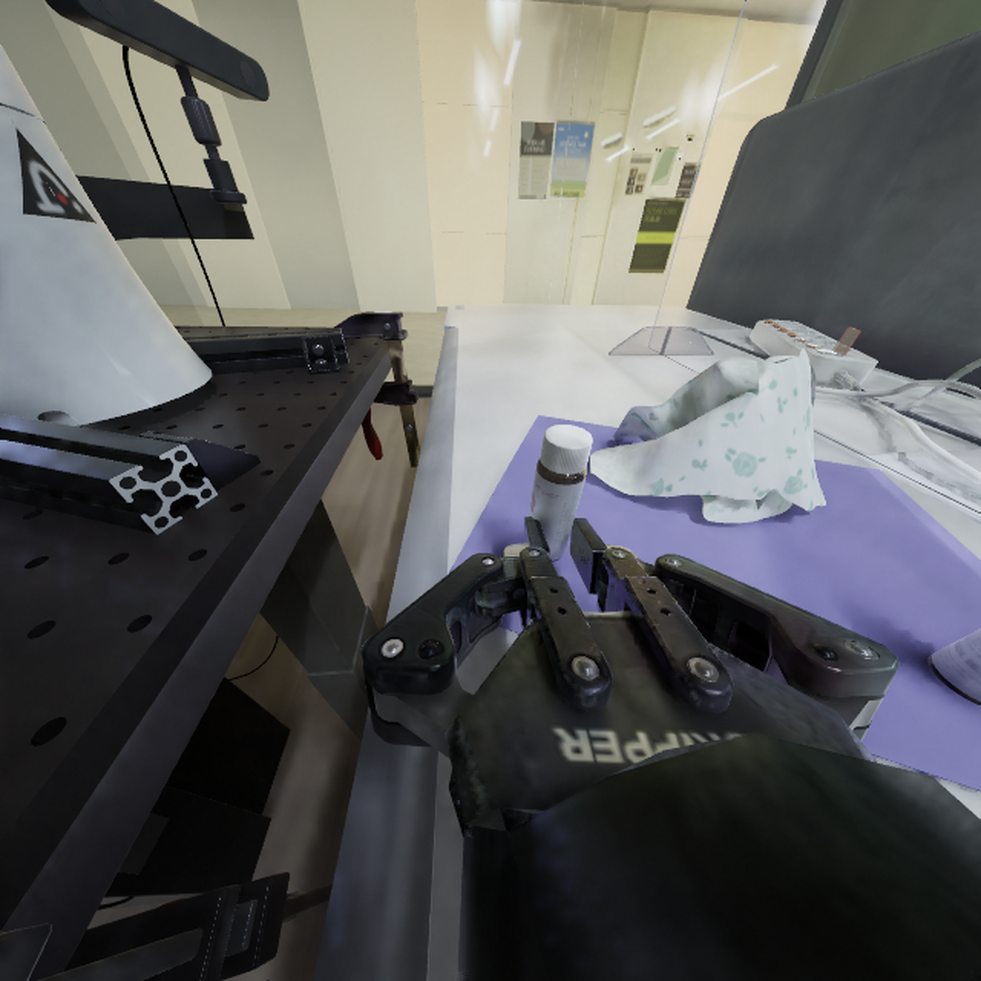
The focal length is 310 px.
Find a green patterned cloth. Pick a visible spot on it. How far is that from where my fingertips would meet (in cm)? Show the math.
Where the fingertips would meet: at (555, 535), depth ~ 16.9 cm
Green patterned cloth: at (765, 468), depth ~ 21.0 cm
Ahead = object depth - fingertip depth = 21.0 - 16.9 = 4.1 cm
Right of the fingertips ~ 15.1 cm
Down from the fingertips ~ -3.8 cm
Distance = sqrt(ahead**2 + right**2 + down**2) = sqrt(4.1**2 + 15.1**2 + (-3.8)**2) = 16.1 cm
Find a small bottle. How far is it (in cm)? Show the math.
Position in the image: (569, 456)
Edge pixels: (533, 486), (579, 498)
Apparent span = sqrt((579 - 533)**2 + (498 - 486)**2) = 48 px
Actual span ~ 2.2 cm
Distance from the camera = focal length * actual span / apparent span = 310 * 2.2 / 48 = 14.2 cm
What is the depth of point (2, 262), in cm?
15.8
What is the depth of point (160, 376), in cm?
21.5
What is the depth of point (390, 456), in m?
1.611
